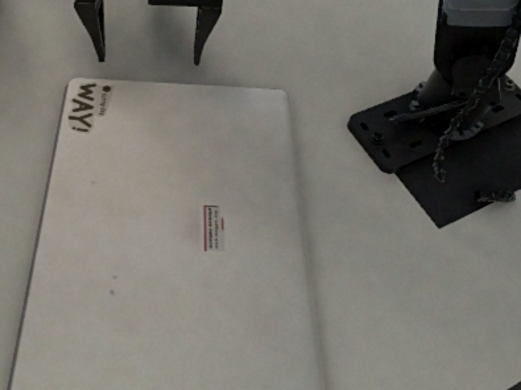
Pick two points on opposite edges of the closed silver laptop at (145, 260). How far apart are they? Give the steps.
Real size ≈ 22.6 cm
Edges: (31, 257), (309, 266)
Apparent size = √((309 - 31)² + (266 - 257)²) = 278 px
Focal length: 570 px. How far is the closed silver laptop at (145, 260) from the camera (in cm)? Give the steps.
Depth = focal length · real size / apparent size = 570 · 22.6 / 278 = 46.3 cm
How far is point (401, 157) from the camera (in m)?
0.546
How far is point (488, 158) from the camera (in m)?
0.565
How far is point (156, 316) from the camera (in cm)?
43.6
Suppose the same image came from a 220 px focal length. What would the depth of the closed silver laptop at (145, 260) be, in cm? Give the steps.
Depth = focal length · real size / apparent size = 220 · 22.6 / 278 = 17.9 cm
